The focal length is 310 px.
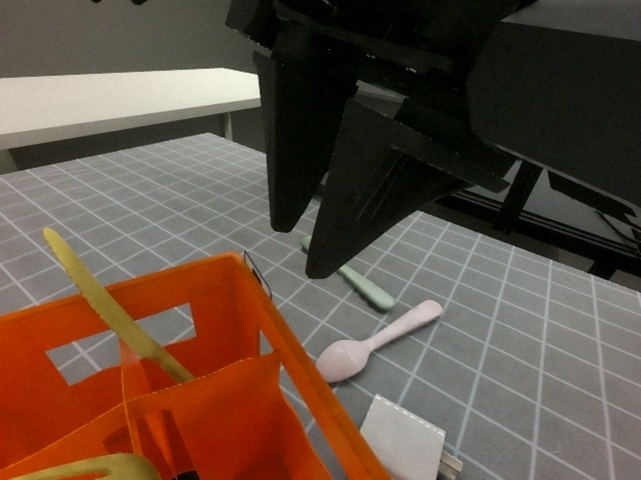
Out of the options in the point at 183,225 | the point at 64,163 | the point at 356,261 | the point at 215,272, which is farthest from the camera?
the point at 64,163

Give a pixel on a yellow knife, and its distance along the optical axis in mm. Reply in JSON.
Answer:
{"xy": [150, 352], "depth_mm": 157}

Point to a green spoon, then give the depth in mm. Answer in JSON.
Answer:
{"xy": [366, 287], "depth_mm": 350}

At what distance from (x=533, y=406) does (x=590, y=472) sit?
0.158ft

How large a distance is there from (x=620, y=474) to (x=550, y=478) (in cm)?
5.4

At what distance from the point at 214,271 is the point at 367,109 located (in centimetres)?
13.7

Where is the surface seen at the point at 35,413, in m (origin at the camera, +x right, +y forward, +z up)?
(-0.152, 0.165, -0.093)

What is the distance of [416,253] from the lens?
42.4cm

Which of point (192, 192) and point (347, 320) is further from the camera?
point (192, 192)

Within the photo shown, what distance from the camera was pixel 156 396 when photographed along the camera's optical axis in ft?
0.395

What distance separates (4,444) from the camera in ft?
0.492

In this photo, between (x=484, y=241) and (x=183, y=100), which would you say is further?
(x=183, y=100)

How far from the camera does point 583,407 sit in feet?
0.844

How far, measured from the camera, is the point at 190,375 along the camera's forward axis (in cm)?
18.8

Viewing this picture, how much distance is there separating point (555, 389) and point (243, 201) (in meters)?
0.453

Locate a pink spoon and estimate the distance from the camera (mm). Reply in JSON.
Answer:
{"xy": [334, 363], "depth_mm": 262}

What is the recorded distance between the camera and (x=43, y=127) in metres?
0.673

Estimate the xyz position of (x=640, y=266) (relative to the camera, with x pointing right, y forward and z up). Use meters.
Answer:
(0.536, 0.517, -0.044)

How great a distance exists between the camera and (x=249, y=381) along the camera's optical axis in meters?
0.151

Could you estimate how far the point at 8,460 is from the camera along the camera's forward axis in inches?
5.87
